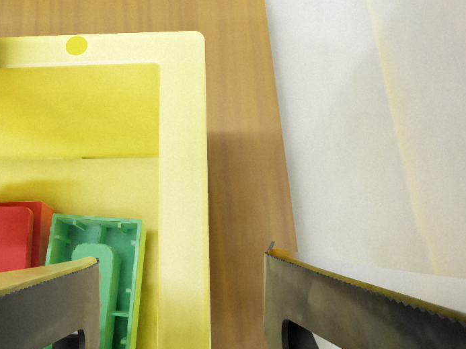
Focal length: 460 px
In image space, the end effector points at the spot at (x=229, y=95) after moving up.
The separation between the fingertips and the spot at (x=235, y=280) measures 8.4 cm.
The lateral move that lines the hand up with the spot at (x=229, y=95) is 2.0 cm to the right.
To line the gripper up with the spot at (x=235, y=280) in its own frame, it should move 2.0 cm to the right and 3.8 cm down.
